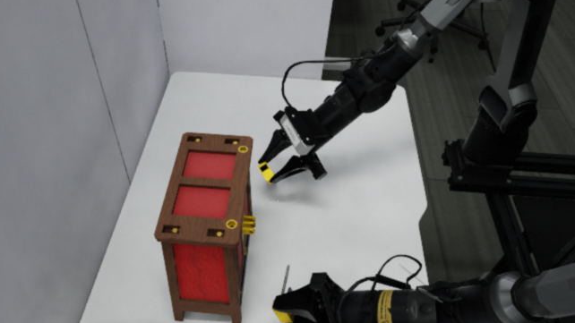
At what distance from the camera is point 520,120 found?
82.3 cm

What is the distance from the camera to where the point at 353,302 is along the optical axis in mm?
546

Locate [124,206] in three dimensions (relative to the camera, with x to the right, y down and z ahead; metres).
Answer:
(-0.322, 0.088, 0.844)

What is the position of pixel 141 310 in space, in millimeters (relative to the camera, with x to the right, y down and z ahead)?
(-242, 245, 697)

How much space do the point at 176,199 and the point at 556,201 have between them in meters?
0.78

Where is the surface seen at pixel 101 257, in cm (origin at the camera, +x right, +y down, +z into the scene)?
(-33.0, 17.0, 75.2)

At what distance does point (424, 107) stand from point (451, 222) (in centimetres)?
72.4

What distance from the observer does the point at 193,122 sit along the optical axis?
1.03 m

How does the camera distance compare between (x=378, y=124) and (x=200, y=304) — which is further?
(x=378, y=124)

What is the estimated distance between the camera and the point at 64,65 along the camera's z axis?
1.934 feet

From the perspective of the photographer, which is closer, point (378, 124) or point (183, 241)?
point (183, 241)

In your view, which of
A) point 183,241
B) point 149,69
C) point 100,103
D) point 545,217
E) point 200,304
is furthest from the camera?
point 149,69

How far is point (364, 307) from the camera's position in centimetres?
52.8

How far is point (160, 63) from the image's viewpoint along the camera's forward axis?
1087 mm

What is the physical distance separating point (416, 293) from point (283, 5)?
75.3 cm

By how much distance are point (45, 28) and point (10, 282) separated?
1.021ft

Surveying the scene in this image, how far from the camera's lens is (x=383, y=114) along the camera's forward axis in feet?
3.57

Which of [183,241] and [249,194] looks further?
[249,194]

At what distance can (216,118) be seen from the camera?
1.04 m

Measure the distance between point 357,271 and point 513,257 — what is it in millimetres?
301

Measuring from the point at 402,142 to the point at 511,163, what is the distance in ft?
0.71

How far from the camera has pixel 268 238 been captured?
0.82 meters

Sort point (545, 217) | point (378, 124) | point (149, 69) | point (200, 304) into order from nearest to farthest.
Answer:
point (200, 304) < point (545, 217) < point (149, 69) < point (378, 124)
